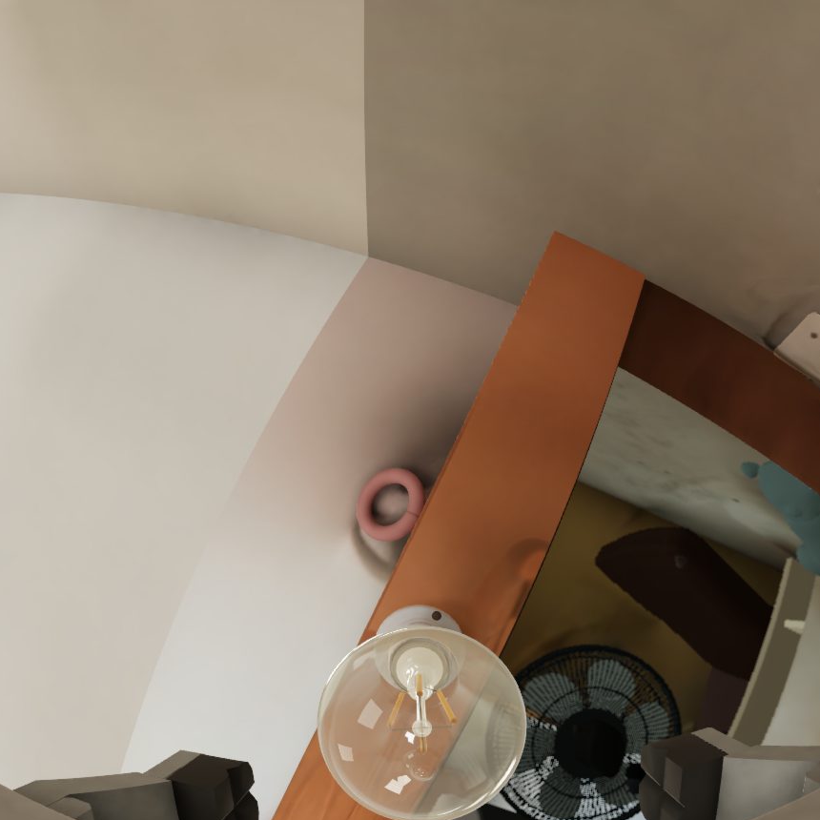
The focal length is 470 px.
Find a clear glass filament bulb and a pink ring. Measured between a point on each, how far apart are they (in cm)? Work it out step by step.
Clear glass filament bulb: pixel (424, 731), depth: about 10.0 cm
Pink ring: pixel (366, 510), depth: about 36.4 cm
Gap in the image plane: about 5.8 cm
Depth gap = 36.4 - 10.0 = 26.4 cm
Total distance = sqrt(gap in the image plane^2 + depth gap^2) = sqrt(5.8^2 + 26.4^2) = 27.0 cm
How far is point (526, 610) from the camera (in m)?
0.264
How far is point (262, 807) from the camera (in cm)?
31.9
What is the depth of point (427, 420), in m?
0.394
